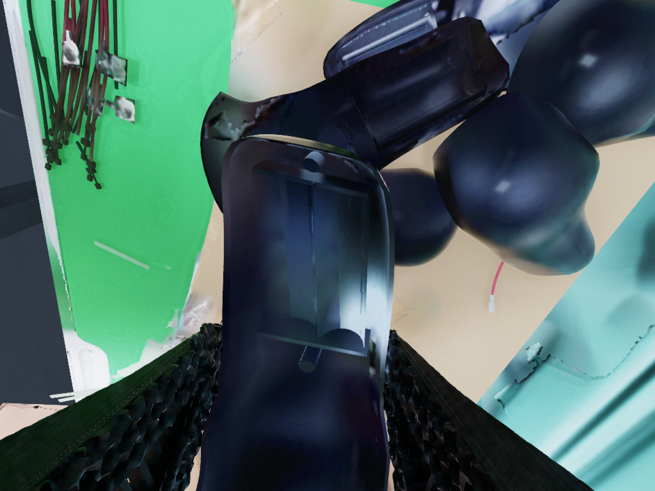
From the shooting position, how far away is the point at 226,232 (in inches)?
2.87

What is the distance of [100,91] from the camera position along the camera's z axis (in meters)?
0.166

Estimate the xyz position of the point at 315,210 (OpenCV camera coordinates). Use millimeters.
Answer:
(-3, -9, 69)

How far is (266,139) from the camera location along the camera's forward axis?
0.064 metres

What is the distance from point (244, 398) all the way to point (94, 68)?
200 millimetres

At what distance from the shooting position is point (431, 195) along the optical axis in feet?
0.523

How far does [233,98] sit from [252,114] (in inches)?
0.57

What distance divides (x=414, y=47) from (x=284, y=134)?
0.258 feet

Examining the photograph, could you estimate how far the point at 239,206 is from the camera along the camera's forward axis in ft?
0.242

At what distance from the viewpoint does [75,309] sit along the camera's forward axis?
24.9 centimetres

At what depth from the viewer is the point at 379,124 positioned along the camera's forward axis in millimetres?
141

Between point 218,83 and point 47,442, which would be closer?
point 47,442

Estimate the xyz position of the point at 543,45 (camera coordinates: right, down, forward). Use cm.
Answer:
(9.5, -8.8, 12.3)

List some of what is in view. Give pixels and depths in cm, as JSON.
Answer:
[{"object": "wired black housing", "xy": [520, 174], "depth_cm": 11.9}, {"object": "wired terminal sets", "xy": [61, 123], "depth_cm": 17.5}]

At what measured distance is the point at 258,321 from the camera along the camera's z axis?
0.091 meters

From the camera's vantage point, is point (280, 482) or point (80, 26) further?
point (80, 26)

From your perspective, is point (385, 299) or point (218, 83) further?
point (218, 83)

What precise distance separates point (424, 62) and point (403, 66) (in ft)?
0.035
